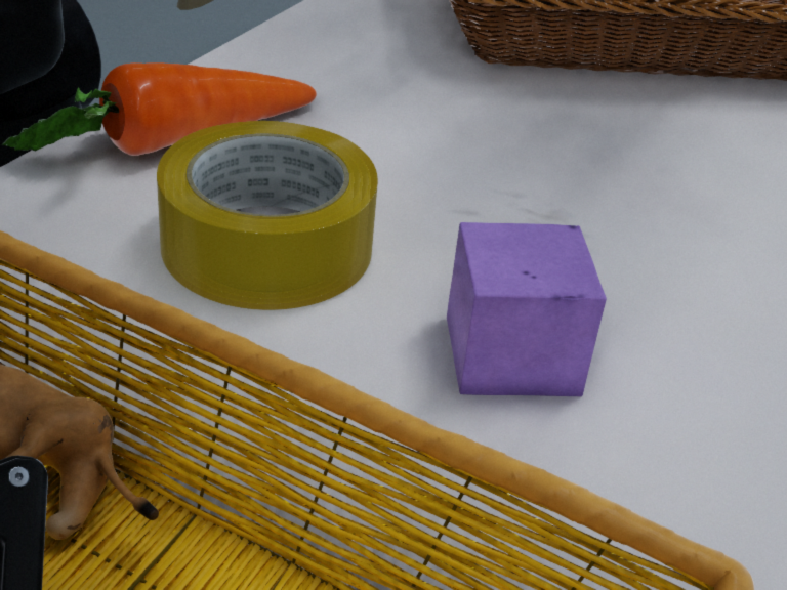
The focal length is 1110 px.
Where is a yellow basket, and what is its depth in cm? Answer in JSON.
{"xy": [182, 540], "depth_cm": 42.6}
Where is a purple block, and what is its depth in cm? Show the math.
Pixel: (499, 322)
Edge pixels: (524, 395), (528, 223)
Size in the image = √((528 - 524)² + (395 - 223)²) = 172 px
Actual size ≈ 8.0 cm
Distance from the camera = focal length · actual size / size in the image = 1110 · 8.0 / 172 = 51.6 cm
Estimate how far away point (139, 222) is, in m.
0.603
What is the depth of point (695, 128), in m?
0.745
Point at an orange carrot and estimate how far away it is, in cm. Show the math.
Pixel: (140, 90)
Edge pixels: (159, 62), (159, 149)
Size in the image = 149 - 62 = 87 px
Actual size ≈ 5.0 cm
Distance from the camera = focal length · actual size / size in the image = 1110 · 5.0 / 87 = 63.8 cm
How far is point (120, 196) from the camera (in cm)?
62.2
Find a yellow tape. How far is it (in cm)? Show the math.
Pixel: (222, 161)
Edge pixels: (159, 215), (374, 215)
Size in the image = 374 - 159 = 215 px
Actual size ≈ 10.6 cm
Distance from the camera = focal length · actual size / size in the image = 1110 · 10.6 / 215 = 54.7 cm
